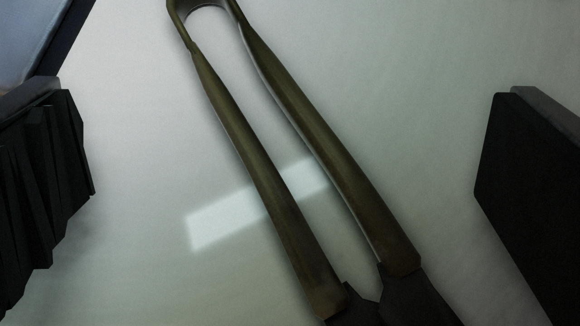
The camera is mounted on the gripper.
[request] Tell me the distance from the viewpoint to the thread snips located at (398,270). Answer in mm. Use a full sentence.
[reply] Seen from the camera, the thread snips located at (398,270) lie at a depth of 90 mm.
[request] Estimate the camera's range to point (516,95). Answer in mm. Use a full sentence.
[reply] The estimated depth of point (516,95) from the camera is 80 mm.
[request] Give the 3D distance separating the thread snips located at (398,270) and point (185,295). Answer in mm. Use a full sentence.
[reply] A straight line from the thread snips located at (398,270) to point (185,295) would be 39 mm long.
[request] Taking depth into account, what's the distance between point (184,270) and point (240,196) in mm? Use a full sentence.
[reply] From point (184,270) to point (240,196) it is 18 mm.
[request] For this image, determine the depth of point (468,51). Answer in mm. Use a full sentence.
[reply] The camera's distance to point (468,51) comes out to 113 mm.
